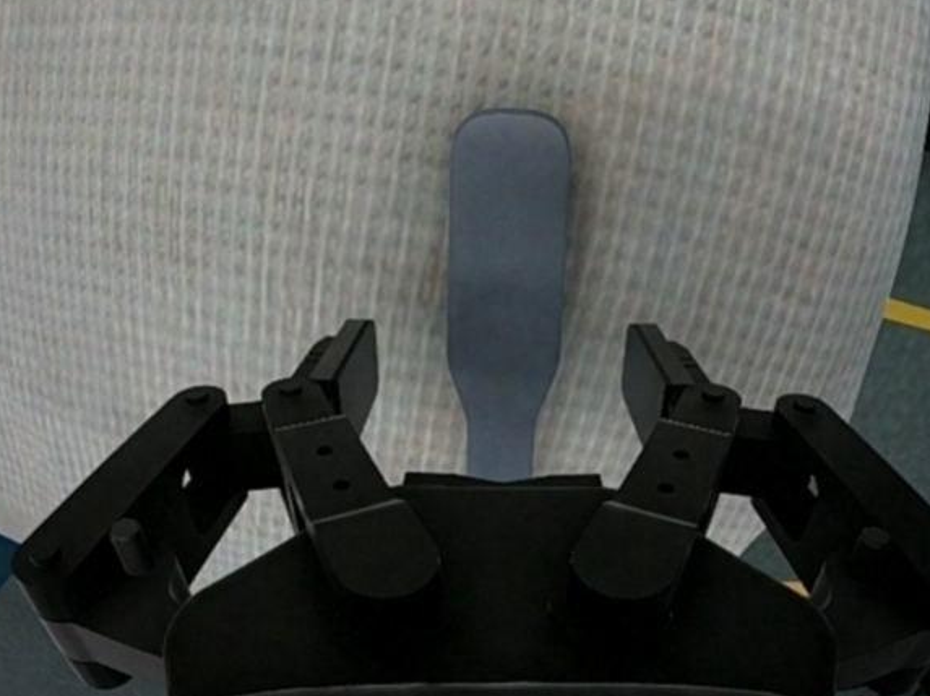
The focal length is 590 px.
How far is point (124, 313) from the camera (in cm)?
23.2
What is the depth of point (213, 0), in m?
0.19
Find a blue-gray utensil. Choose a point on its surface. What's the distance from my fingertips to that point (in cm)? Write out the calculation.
Where the fingertips would meet: at (501, 355), depth ≈ 15.4 cm
Blue-gray utensil: at (486, 190), depth ≈ 18.4 cm
Forward = object depth − fingertip depth = 18.4 − 15.4 = 3.0 cm
Right of the fingertips ≈ -0.5 cm
Down from the fingertips ≈ -4.8 cm
Distance = √(forward² + right² + down²) = √(3.0² + (-0.5)² + (-4.8)²) = 5.7 cm
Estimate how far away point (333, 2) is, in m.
0.20
